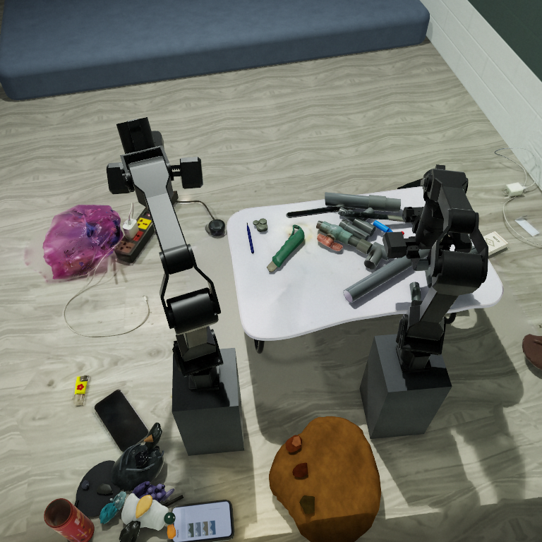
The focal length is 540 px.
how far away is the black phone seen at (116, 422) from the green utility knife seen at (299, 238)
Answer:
Approximately 0.67 m
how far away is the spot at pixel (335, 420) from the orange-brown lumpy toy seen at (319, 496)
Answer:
Approximately 0.18 m
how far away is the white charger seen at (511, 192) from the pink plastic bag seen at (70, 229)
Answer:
Approximately 1.48 m
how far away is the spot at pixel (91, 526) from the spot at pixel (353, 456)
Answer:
Approximately 0.62 m
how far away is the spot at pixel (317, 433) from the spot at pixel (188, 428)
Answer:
Approximately 0.30 m
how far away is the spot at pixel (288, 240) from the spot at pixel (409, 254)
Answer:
Approximately 0.33 m
